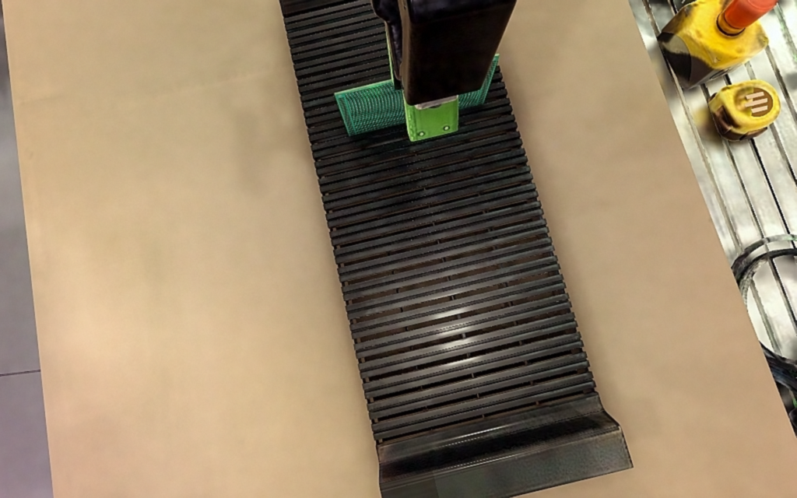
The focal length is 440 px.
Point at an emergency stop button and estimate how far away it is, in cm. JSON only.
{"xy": [734, 33], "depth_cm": 48.8}
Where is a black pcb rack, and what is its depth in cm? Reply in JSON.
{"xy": [468, 459], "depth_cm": 31.8}
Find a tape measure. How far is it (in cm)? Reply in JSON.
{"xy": [739, 107], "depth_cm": 50.2}
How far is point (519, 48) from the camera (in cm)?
42.2
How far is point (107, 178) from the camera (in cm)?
41.5
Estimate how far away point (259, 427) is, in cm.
37.3
